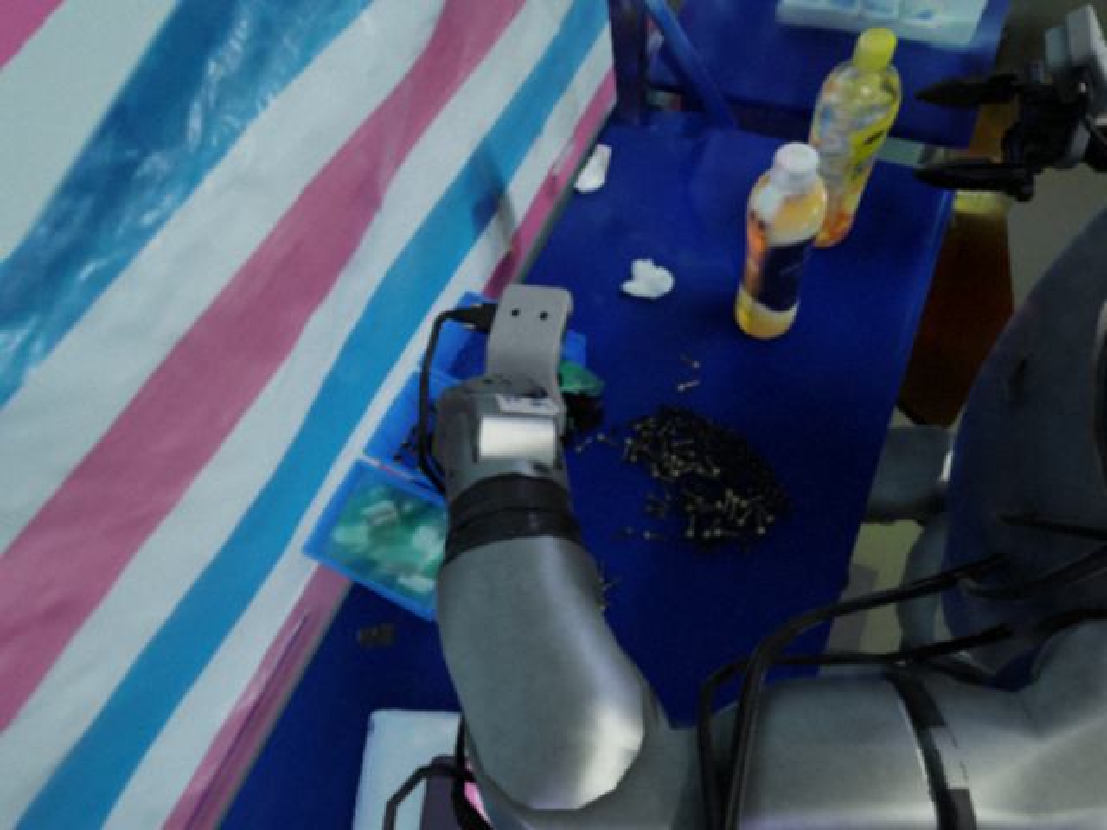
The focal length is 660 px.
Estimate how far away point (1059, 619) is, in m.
0.24
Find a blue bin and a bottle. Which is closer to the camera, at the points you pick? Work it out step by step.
Blue bin: pixel (358, 469), depth ≈ 60.0 cm
Bottle: pixel (780, 217), depth ≈ 48.3 cm
Comparison: 48.3 < 60.0
Answer: bottle
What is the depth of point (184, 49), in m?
0.38
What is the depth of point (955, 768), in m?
0.20
